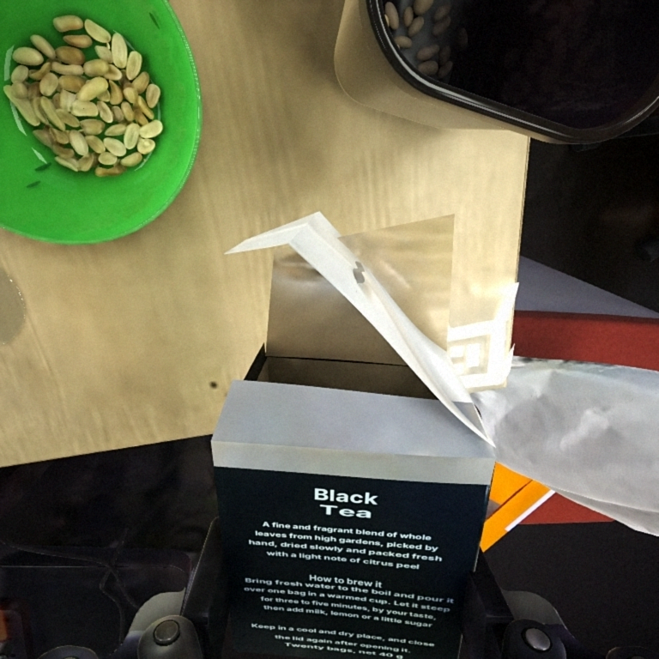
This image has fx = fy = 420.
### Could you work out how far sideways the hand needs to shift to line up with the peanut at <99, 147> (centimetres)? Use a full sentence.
Laterally, the peanut at <99, 147> lies away from the gripper tips by 15.7 cm left.

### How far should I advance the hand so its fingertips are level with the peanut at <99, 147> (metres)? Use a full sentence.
In the gripper's forward direction, the gap from the tips to the peanut at <99, 147> measures 0.175 m.

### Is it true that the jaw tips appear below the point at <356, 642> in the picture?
No.

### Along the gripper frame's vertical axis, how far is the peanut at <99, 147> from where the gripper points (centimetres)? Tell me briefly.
You'd move 15.2 cm up.

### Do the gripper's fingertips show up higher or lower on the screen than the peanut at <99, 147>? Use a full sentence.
In the shot, the gripper's fingertips appear lower than the peanut at <99, 147>.

